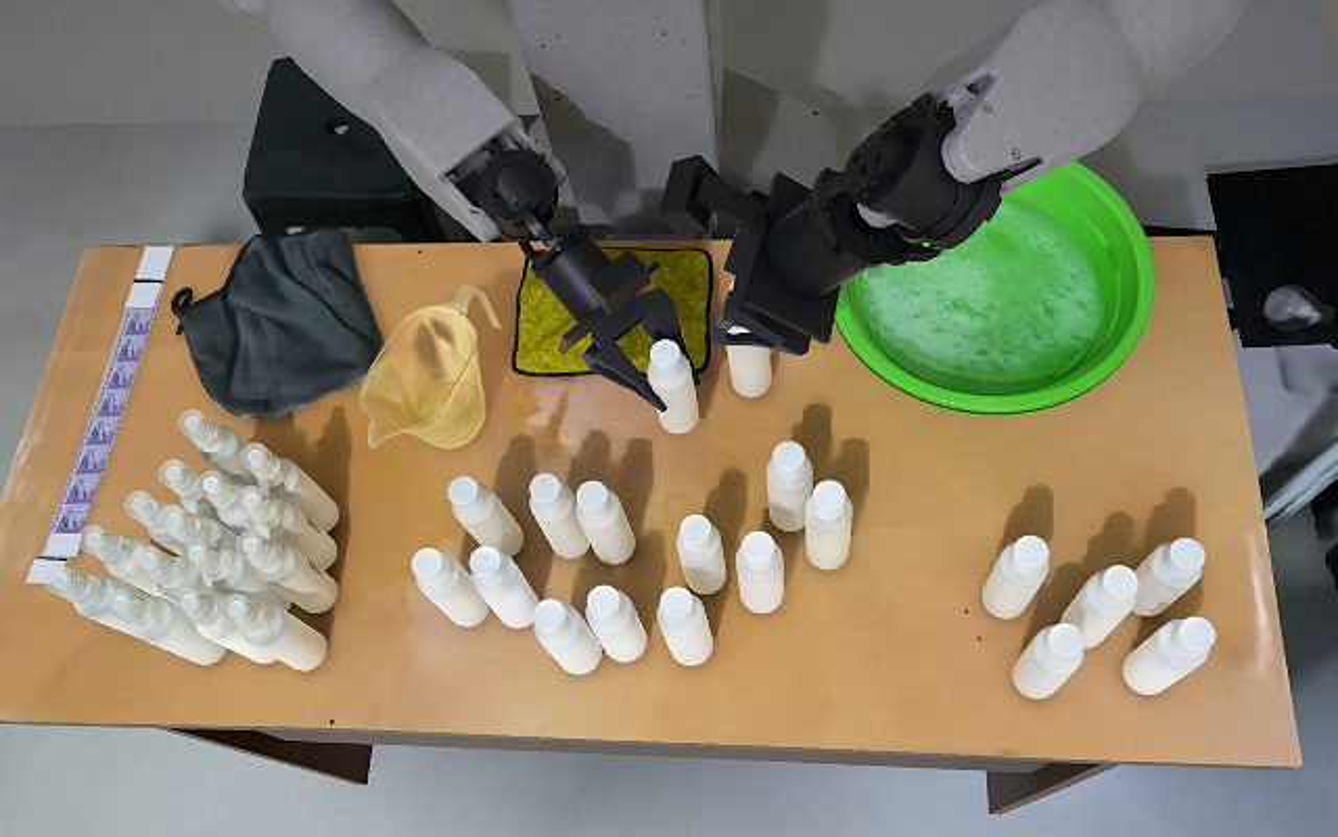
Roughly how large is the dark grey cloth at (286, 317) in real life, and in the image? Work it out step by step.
Real span ≈ 18.8 cm
Edge pixels: (192, 357), (363, 286)
Apparent span = √((363 − 192)² + (357 − 286)²) = 185 px
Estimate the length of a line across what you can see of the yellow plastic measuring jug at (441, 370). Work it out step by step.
Real span ≈ 10.0 cm
Edge pixels: (376, 359), (480, 377)
Apparent span = √((480 − 376)² + (377 − 359)²) = 106 px
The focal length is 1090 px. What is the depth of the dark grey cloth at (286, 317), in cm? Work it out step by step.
Distance = focal length × real span ÷ apparent span = 1090 × 18.8 ÷ 185 = 110.8 cm
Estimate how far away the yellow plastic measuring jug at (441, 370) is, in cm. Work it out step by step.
Distance = focal length × real span ÷ apparent span = 1090 × 10.0 ÷ 106 = 102.8 cm
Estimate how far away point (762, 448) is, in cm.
101.9
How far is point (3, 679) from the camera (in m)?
1.00
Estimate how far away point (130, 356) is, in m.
1.12
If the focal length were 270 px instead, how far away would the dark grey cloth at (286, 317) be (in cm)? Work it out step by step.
Distance = focal length × real span ÷ apparent span = 270 × 18.8 ÷ 185 = 27.4 cm
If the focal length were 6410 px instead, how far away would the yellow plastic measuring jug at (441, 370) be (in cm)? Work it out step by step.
Distance = focal length × real span ÷ apparent span = 6410 × 10.0 ÷ 106 = 604.7 cm
